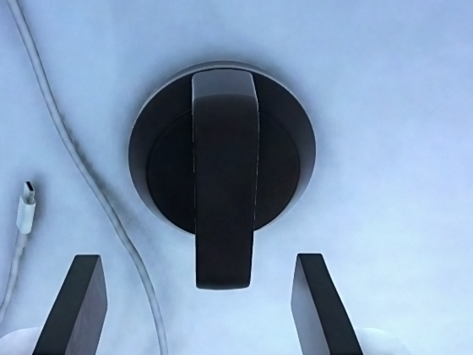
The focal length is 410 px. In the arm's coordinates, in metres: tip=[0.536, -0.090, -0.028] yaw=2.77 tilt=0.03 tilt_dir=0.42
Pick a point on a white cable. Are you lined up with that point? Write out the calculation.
White cable: at (163, 346)
Where the gripper would land: (200, 258)
Offset right in the picture ≈ -0.018 m
Offset up in the picture ≈ -0.072 m
Picture right, in the arm's axes = (cos(yaw), sin(yaw)) = (cos(2.77), sin(2.77)) = (-0.932, 0.363)
Picture up, in the arm's axes = (-sin(yaw), cos(yaw)) = (-0.363, -0.932)
Move = offset right × picture right + offset up × picture up = -0.018 × (-0.932, 0.363) + (-0.072) × (-0.363, -0.932) = (0.043, 0.061) m
Goal = tip + move = (0.536, -0.090) + (0.043, 0.061) = (0.579, -0.029) m
Length of the move = √(0.043² + 0.061²) = 0.075 m
Lined up (within 0.02 m)? 0.075 ≥ 0.02, so no
